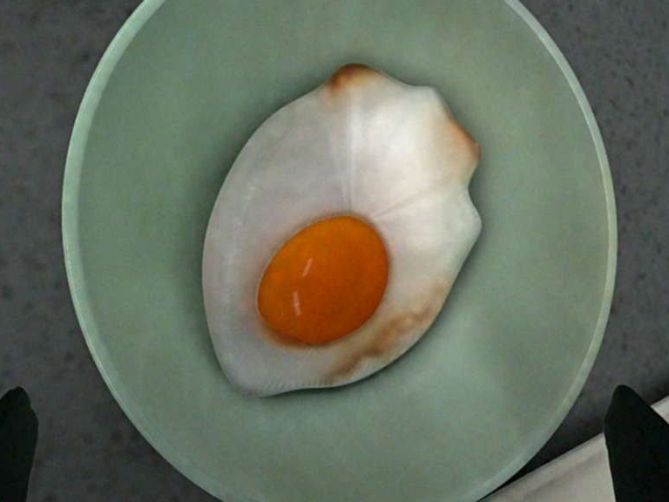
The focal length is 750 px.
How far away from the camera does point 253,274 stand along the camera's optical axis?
0.200 meters

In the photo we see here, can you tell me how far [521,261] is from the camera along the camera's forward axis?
210mm

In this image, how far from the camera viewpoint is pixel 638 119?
28.8 cm

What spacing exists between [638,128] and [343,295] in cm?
15.4

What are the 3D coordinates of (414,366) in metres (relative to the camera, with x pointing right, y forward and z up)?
(0.023, 0.213, -0.033)

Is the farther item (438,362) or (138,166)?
(438,362)

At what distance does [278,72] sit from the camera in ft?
0.672

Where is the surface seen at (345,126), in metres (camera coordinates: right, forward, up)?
(0.003, 0.207, 0.034)

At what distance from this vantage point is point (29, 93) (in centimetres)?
20.1

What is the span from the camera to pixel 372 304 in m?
0.208

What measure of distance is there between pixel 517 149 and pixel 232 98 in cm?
7.9

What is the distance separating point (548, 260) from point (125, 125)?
0.377ft

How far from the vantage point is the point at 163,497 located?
20.9 cm

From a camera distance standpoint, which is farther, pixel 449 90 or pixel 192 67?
pixel 449 90

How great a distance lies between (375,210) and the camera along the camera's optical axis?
21.1 cm

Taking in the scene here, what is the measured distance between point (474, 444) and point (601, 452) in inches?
4.12

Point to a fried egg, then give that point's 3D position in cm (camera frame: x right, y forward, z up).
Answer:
(390, 232), at (1.6, 21.2, 0.5)
